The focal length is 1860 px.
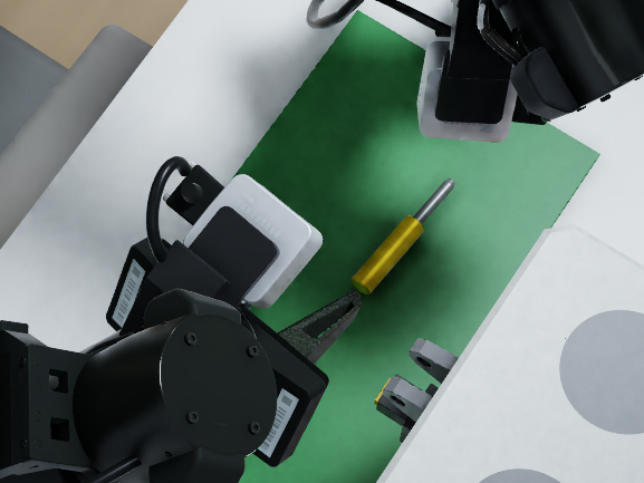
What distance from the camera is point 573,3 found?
0.758m

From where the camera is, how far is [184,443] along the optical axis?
67.1cm

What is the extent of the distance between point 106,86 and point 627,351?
0.555m

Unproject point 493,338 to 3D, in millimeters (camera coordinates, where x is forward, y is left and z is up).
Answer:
(718, -66, -37)

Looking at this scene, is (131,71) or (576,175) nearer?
(576,175)

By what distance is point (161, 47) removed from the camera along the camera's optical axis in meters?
0.983

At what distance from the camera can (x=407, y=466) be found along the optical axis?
0.699m

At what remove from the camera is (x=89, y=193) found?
3.124 feet

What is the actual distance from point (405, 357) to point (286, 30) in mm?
192

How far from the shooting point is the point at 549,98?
0.768m

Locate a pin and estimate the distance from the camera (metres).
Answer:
(403, 230), 0.931 metres

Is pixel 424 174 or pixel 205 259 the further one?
pixel 424 174

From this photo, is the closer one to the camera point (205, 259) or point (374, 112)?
point (205, 259)

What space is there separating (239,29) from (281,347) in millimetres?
246

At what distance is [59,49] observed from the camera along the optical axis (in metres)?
1.822

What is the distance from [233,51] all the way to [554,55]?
259mm

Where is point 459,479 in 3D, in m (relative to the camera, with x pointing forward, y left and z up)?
(0.698, -0.051, -0.089)

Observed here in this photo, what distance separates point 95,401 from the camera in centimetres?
69.5
